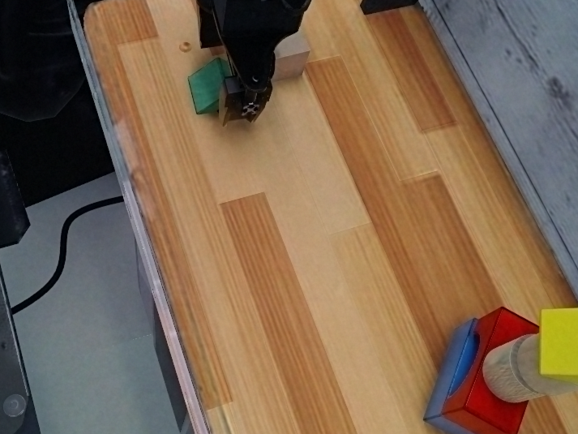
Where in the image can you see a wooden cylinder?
(507, 367)

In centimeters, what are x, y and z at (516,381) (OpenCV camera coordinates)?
(10.5, 7.6, 32.0)

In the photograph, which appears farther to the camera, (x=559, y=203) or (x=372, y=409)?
(x=559, y=203)

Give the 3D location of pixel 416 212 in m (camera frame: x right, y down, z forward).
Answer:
(0.082, -0.003, 0.444)

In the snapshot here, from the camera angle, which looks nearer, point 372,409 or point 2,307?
point 2,307

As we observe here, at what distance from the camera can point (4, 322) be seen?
34.4 centimetres

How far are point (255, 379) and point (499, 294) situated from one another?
0.537ft

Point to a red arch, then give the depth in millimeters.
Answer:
[487, 408], 342 millimeters

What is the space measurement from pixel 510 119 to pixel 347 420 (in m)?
0.222

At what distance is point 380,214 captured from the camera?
0.439 m

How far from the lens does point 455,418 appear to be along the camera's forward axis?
35.8cm

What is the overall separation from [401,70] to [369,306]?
0.177m

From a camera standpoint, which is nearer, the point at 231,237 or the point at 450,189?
the point at 231,237

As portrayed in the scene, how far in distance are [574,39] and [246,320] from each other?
0.242 metres

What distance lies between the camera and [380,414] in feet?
1.277

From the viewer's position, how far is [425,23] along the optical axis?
507mm

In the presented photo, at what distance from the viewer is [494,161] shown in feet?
1.543

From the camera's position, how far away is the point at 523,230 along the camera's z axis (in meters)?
0.453

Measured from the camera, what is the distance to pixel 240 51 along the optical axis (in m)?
0.376
